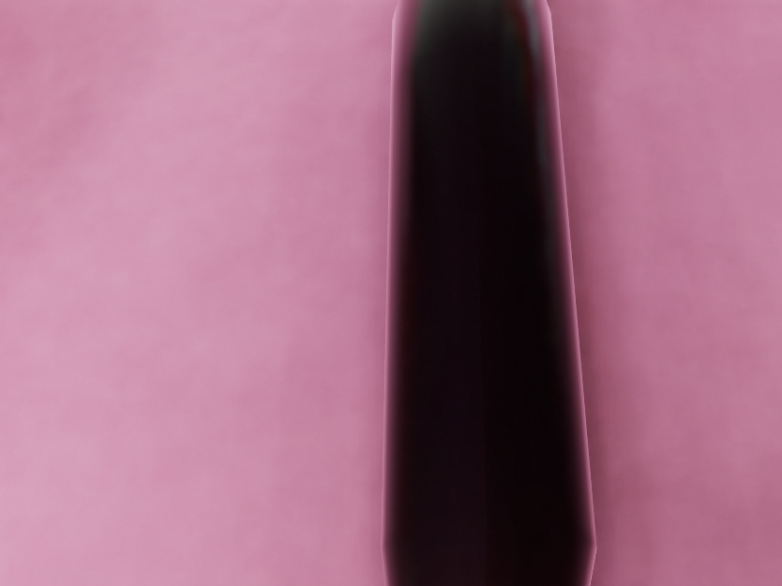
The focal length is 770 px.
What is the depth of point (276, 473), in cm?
12.0
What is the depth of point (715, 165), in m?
0.136
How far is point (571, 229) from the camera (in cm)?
13.3
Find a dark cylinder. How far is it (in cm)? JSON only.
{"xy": [488, 442], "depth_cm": 8.0}
